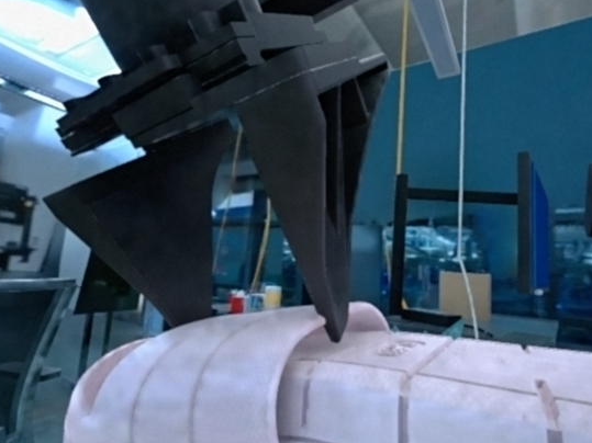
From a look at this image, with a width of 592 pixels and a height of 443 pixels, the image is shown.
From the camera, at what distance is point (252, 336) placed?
97 mm

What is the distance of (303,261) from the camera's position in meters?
0.099

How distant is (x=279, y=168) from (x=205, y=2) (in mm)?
63

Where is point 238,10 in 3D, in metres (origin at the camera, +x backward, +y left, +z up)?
(-0.089, 0.014, 0.053)

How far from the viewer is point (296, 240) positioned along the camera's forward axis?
9.7 centimetres

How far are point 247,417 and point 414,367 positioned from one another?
1.62 inches

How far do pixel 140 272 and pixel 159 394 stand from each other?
0.171 ft

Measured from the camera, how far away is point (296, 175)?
0.087m

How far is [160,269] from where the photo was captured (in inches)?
5.58

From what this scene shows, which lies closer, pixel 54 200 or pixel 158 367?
pixel 158 367

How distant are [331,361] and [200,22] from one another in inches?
3.62

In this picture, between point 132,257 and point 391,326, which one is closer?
point 132,257

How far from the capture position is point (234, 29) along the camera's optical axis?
8.4cm

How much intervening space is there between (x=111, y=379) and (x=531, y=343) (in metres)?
0.904

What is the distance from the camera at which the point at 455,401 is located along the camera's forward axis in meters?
0.061

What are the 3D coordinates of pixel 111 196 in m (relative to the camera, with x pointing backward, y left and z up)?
(-0.134, 0.068, 0.009)

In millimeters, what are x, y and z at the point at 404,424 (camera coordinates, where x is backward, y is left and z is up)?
(-67, -23, -42)

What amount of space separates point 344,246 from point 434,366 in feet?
0.173

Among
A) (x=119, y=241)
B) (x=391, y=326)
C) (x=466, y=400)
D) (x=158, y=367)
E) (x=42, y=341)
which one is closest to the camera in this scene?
(x=466, y=400)

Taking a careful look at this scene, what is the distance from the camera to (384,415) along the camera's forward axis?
68 mm

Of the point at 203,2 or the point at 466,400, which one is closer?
the point at 466,400

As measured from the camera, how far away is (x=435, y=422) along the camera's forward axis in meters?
0.062

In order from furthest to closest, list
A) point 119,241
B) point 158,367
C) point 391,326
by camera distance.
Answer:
point 391,326 → point 119,241 → point 158,367
